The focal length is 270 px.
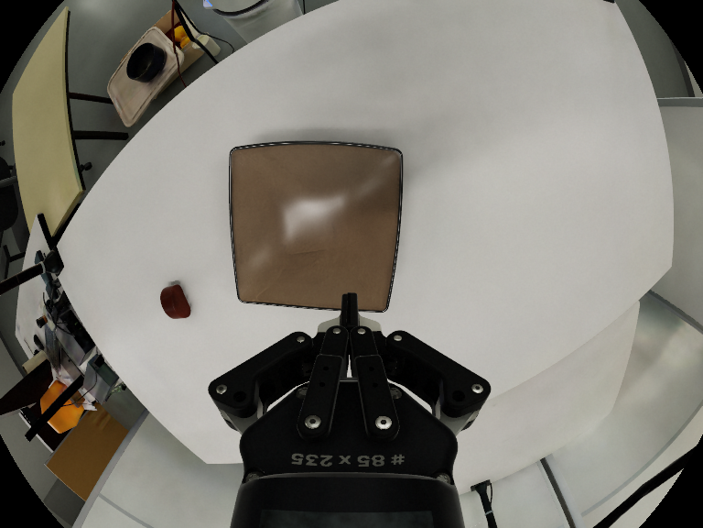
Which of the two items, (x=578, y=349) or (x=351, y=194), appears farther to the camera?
(x=578, y=349)

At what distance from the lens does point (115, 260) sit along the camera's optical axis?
40.0cm

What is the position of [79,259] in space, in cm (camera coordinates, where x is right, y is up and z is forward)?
(-64.3, 1.0, 40.2)

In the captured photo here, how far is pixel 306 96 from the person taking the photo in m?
0.32

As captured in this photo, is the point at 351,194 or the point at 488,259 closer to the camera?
the point at 351,194

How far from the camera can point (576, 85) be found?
28.0cm

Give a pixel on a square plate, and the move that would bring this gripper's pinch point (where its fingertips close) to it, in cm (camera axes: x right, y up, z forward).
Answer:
(335, 239), offset (-2.0, 6.0, 17.6)

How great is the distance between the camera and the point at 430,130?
0.33m

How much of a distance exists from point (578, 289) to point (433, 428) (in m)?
0.53

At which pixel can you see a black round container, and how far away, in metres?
[140, 67], 0.724 metres

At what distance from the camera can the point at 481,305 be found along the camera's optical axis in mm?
416

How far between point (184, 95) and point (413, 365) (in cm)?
46.8

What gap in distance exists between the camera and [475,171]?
34.6 centimetres

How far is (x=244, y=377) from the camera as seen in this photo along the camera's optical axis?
0.348 ft

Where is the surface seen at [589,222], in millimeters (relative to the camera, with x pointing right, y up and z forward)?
(448, 78, 361)

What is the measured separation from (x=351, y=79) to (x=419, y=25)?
0.14m

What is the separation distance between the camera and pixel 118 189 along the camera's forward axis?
13.93 inches

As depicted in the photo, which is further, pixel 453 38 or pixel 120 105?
pixel 120 105

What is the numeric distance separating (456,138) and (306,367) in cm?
35.0
